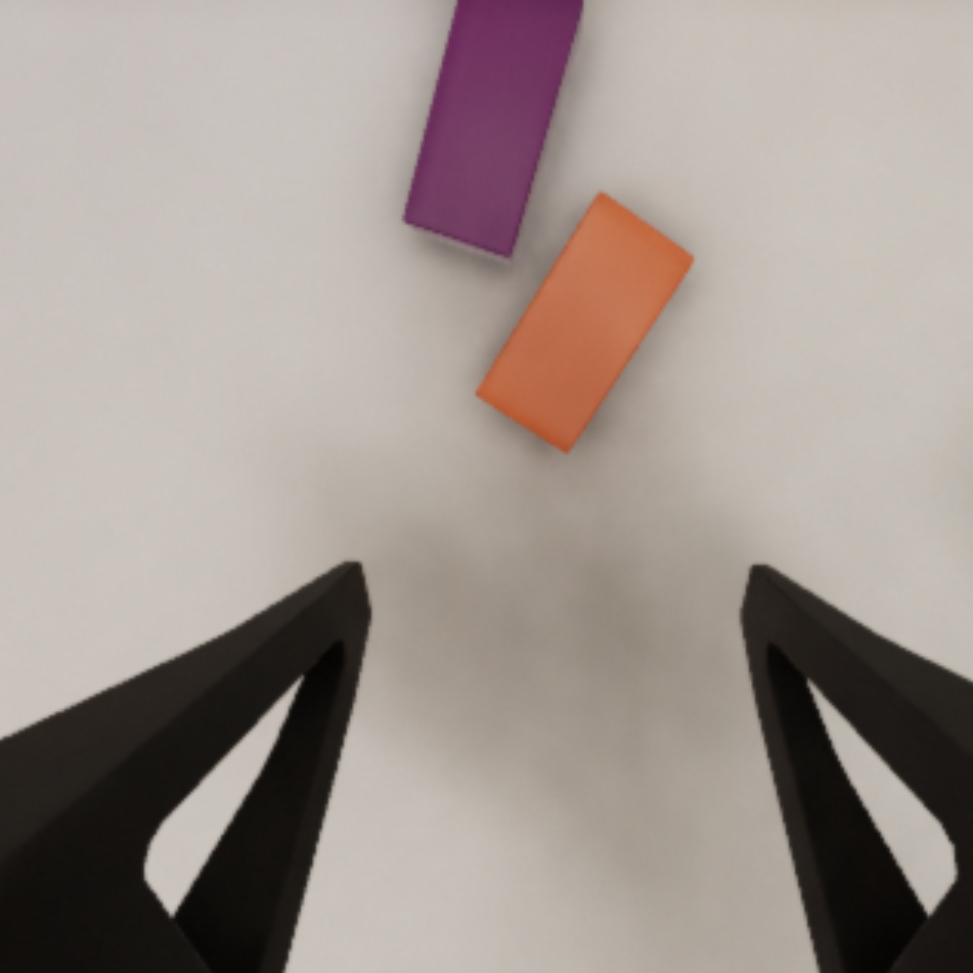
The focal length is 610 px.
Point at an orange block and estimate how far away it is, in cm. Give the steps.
Position in the image: (563, 329)
Edges: (519, 423), (648, 224)
Span in the image = sqrt((648 - 519)^2 + (423 - 224)^2) = 237 px
Actual span ≈ 5.7 cm
Distance from the camera = focal length * actual span / span in the image = 610 * 5.7 / 237 = 14.7 cm
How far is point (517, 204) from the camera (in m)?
0.146
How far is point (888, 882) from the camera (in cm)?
8.7
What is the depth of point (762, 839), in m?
0.202
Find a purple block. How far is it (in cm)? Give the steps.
Position in the image: (489, 108)
Edges: (431, 104), (552, 134)
Span in the image = sqrt((552 - 431)^2 + (134 - 104)^2) = 125 px
Actual span ≈ 2.9 cm
Distance from the camera = focal length * actual span / span in the image = 610 * 2.9 / 125 = 14.2 cm
